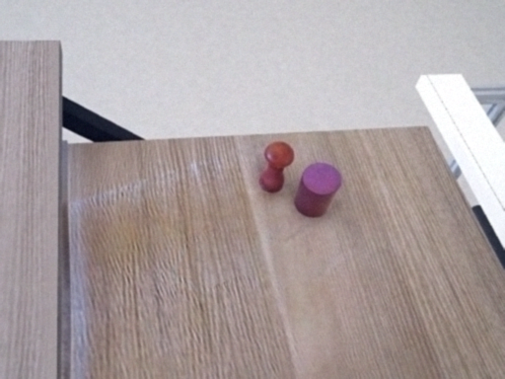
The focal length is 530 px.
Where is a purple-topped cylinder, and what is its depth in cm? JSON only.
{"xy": [320, 184], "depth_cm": 50.4}
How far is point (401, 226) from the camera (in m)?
0.54
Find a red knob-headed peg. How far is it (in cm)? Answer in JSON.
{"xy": [282, 159], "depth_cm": 49.8}
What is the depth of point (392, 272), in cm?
50.4
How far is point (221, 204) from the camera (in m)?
0.52
